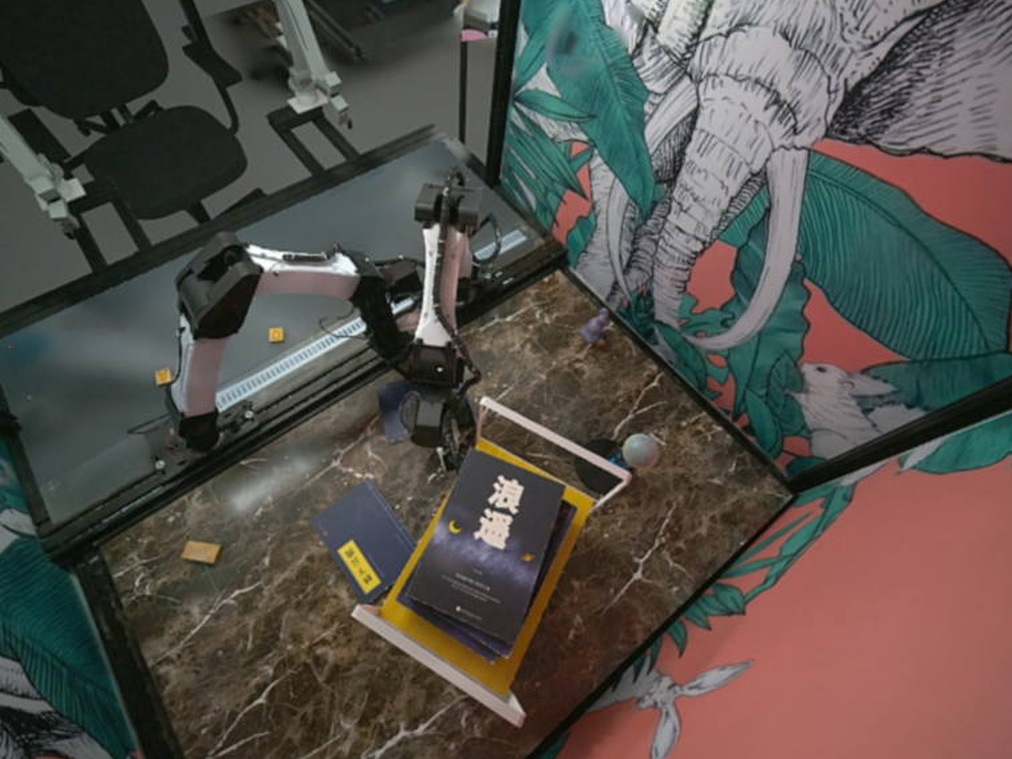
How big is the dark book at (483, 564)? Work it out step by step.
Actual size ≈ 20.9 cm
Opposite edges: (460, 619), (525, 468)
Size in the image = √((525 - 460)² + (619 - 468)²) = 164 px
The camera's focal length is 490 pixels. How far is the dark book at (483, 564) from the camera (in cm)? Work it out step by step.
Depth = focal length × actual size / size in the image = 490 × 20.9 / 164 = 62.4 cm
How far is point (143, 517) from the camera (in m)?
0.916
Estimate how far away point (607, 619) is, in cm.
84.3
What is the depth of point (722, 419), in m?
1.091
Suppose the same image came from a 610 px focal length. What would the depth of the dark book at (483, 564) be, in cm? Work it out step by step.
Depth = focal length × actual size / size in the image = 610 × 20.9 / 164 = 77.7 cm
